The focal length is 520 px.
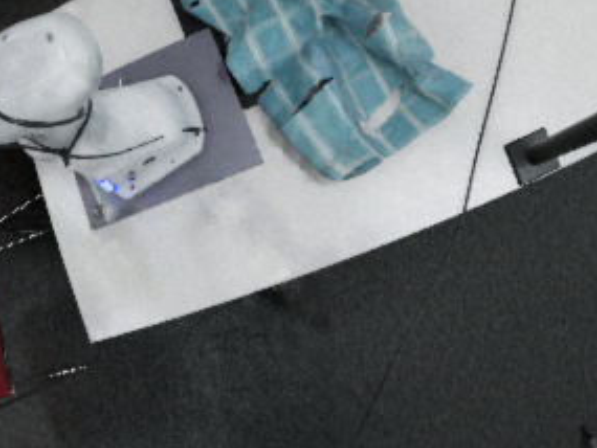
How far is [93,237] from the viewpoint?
2.703 ft

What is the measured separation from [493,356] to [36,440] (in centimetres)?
154.3

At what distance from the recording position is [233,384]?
1.56m

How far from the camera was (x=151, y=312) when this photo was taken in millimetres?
815

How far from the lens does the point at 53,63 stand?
1.397 feet

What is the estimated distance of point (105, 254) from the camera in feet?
2.70

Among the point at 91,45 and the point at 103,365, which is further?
the point at 103,365

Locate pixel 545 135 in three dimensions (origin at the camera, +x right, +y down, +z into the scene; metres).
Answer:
(0.400, -0.131, 0.773)

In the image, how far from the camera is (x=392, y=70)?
75.3cm

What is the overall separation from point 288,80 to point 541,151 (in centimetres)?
39.3

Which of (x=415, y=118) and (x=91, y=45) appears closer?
(x=91, y=45)

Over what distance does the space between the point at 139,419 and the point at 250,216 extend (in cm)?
109.1

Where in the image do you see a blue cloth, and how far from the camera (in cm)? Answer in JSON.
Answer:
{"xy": [281, 45], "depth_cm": 73.6}

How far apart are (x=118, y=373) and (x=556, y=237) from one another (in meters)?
1.44

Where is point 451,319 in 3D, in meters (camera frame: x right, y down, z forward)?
(0.462, 0.289, 1.524)

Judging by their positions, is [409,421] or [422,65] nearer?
[422,65]

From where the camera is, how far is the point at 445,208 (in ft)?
2.60

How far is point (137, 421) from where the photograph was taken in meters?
1.57
